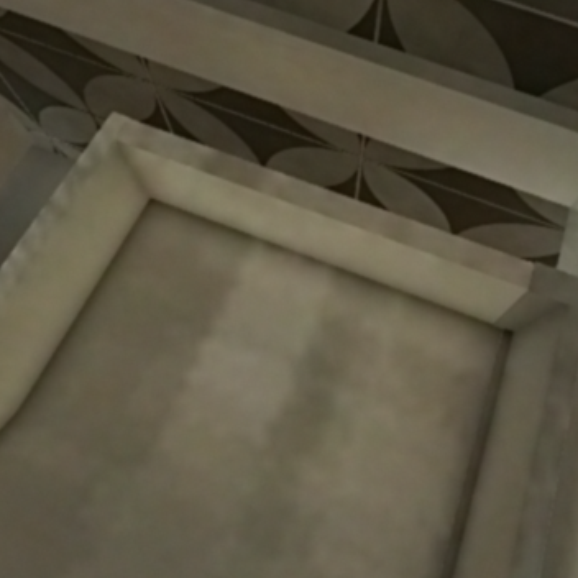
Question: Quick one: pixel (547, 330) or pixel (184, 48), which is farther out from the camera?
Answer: pixel (184, 48)

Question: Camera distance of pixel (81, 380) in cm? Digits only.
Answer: 36.4

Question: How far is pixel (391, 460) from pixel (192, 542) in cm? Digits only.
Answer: 11.4

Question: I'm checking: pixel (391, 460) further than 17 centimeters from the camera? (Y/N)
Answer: Y

